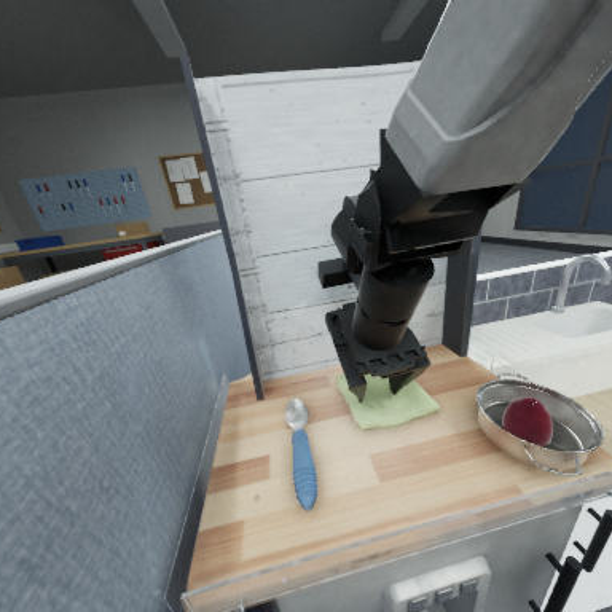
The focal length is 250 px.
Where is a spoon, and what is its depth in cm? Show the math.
Pixel: (300, 437)
Endpoints: (294, 398), (308, 511)
Size in pixels = √((308 − 294)² + (511 − 398)²) = 114 px
Physical size ≈ 13.8 cm
Distance from the camera = focal length × physical size ÷ size in pixels = 250 × 13.8 ÷ 114 = 30.3 cm
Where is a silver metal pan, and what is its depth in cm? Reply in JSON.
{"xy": [558, 455], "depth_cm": 22.4}
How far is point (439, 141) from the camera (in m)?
0.107
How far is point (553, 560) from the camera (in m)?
0.284
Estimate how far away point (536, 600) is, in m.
0.332
